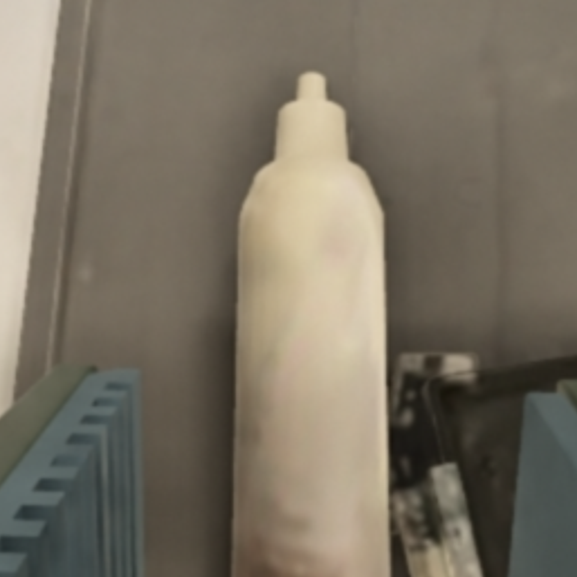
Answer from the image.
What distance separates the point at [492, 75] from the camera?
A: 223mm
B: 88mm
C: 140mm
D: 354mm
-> C
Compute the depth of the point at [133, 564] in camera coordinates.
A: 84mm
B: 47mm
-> A
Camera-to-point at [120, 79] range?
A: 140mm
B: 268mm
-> A
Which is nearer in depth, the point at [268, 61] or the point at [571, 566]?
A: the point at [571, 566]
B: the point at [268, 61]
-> A
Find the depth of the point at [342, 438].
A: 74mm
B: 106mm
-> B
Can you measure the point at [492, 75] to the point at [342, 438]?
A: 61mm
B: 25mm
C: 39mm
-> A
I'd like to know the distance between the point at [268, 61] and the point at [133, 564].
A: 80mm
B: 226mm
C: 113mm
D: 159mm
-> A
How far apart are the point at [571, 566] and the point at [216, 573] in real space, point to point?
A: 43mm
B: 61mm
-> B
